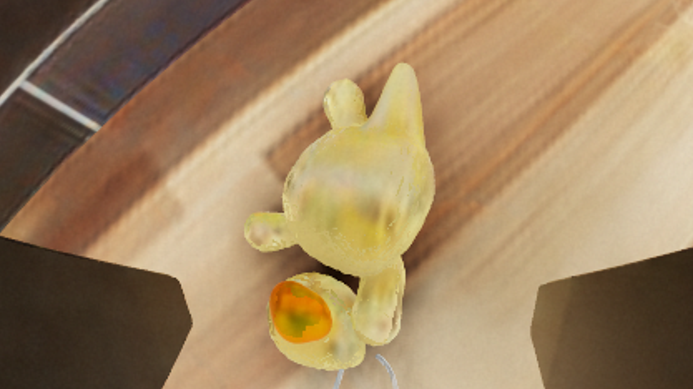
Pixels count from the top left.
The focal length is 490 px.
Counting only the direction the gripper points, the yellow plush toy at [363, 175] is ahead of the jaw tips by 4.0 cm.
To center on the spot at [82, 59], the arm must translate left.
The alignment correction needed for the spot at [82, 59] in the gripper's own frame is 8.8 cm to the left and 3.4 cm up.
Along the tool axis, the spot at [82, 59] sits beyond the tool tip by 6.0 cm.
